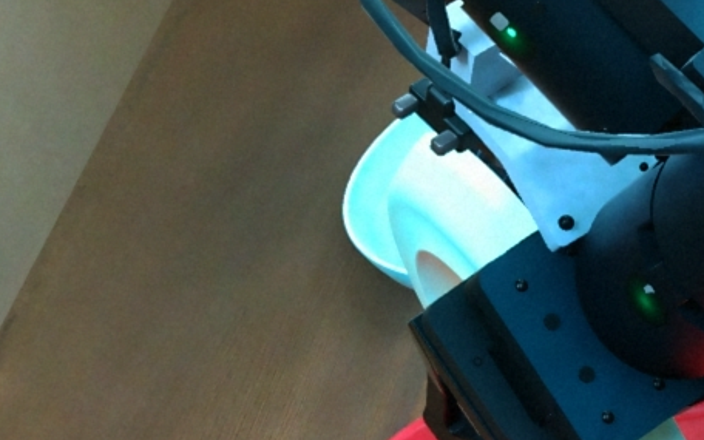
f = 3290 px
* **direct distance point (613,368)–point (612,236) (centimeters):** 4
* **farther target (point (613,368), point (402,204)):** point (402,204)
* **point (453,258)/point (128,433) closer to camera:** point (453,258)
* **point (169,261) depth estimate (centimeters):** 155
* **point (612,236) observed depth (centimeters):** 91
